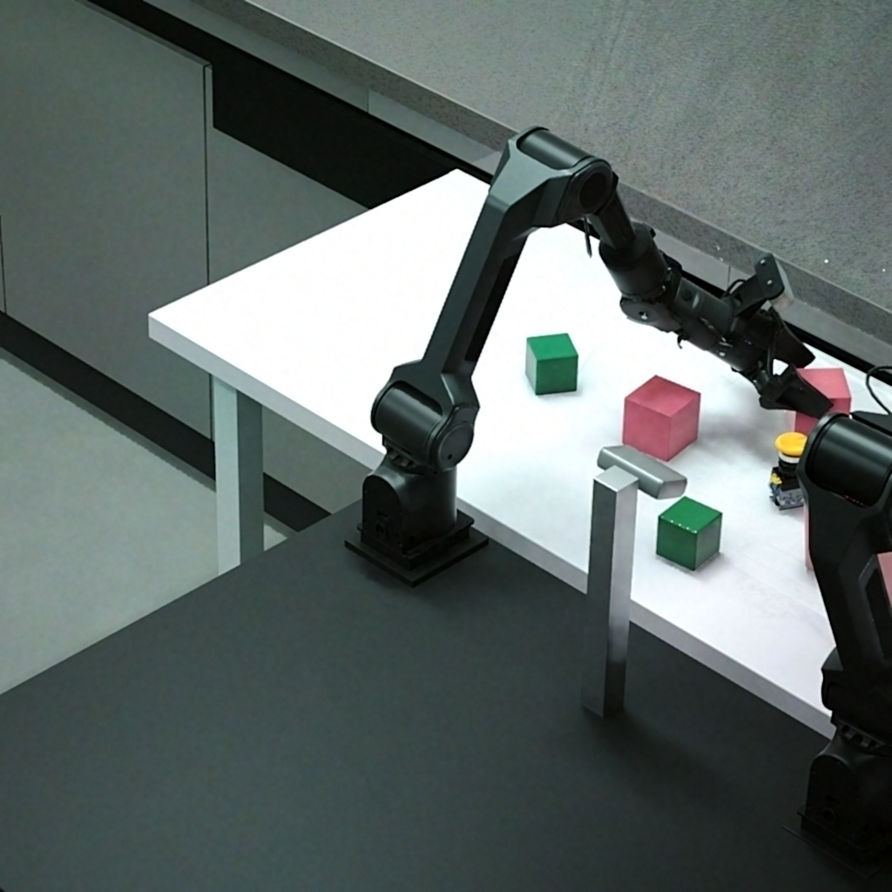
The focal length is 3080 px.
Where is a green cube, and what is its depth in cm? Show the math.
Pixel: (680, 544)
Opposite edges: (675, 563), (702, 503)
Size in the image = sqrt((702 - 675)^2 + (563 - 503)^2) = 66 px
True size: about 6.7 cm
Distance = focal length * true size / size in the image = 3080 * 6.7 / 66 = 312.7 cm
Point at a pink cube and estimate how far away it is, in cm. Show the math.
Pixel: (655, 422)
Opposite edges: (646, 453), (675, 382)
Size in the image = sqrt((675 - 646)^2 + (453 - 382)^2) = 77 px
True size: about 8.3 cm
Distance = focal length * true size / size in the image = 3080 * 8.3 / 77 = 332.0 cm
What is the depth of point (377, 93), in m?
3.87
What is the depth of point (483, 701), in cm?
293.8
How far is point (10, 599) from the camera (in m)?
4.29
